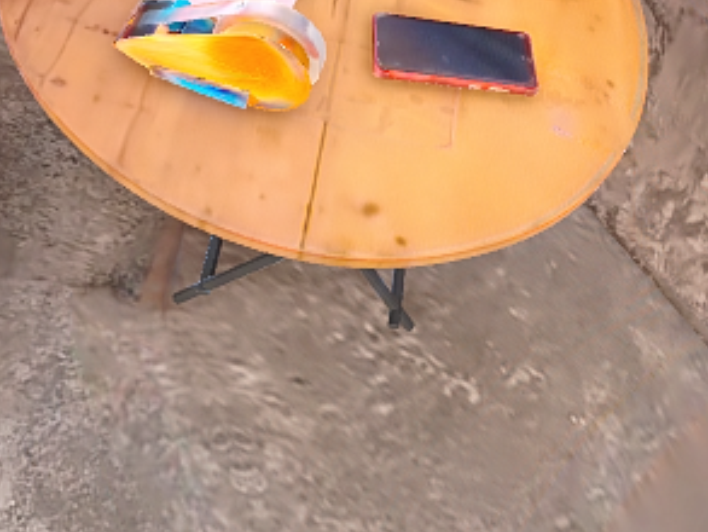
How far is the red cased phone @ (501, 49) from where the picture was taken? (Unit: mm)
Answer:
847
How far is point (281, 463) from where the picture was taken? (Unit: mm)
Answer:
1216
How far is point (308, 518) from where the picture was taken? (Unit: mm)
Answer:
1192
